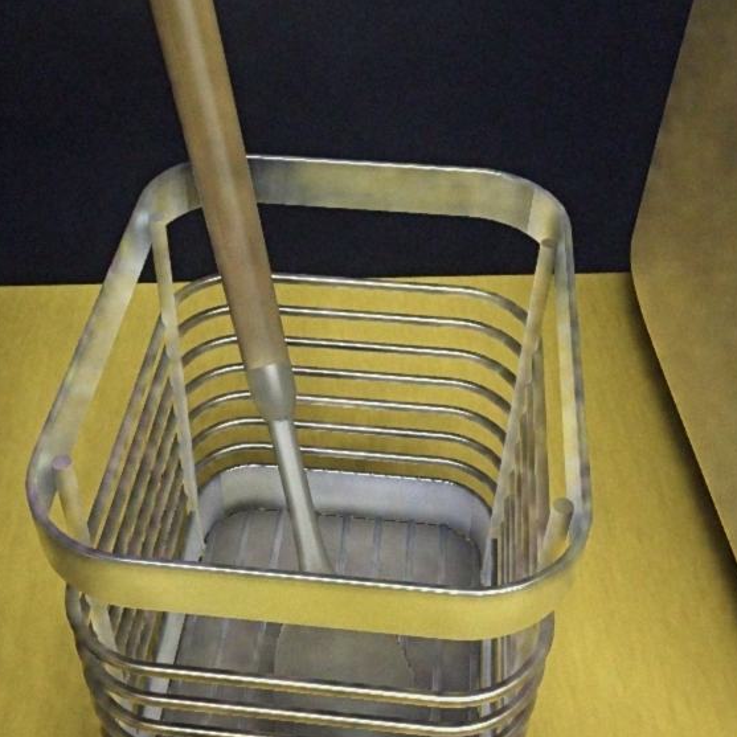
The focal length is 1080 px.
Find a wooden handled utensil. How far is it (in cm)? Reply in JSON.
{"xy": [241, 263], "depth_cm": 19.3}
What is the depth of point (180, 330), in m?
0.222
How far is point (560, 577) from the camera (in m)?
0.136
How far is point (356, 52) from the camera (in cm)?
45.8
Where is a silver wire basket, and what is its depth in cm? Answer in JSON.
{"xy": [432, 605], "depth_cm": 13.4}
